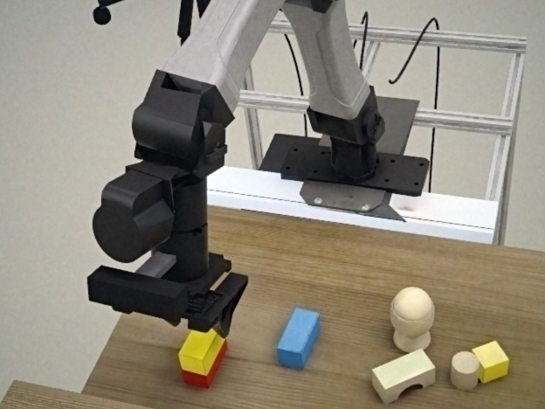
i need the depth for the yellow cube at (x=498, y=368)
(1) 38.8 cm
(2) 99.1 cm
(3) 158.3 cm
(4) 62.0 cm
2
What's the range from the camera to the wooden cup at (x=406, y=339)?
(1) 225.3 cm
(2) 22.2 cm
(3) 48.1 cm
(4) 104.1 cm
4
Give me the range from the camera to the blue block at (x=296, y=343).
(1) 172.0 cm
(2) 287.8 cm
(3) 102.7 cm
3
Give me the direct distance from the yellow cube at (x=498, y=368) to the wooden cup at (x=406, y=339).
(1) 6.5 cm
(2) 17.5 cm
(3) 10.7 cm
3
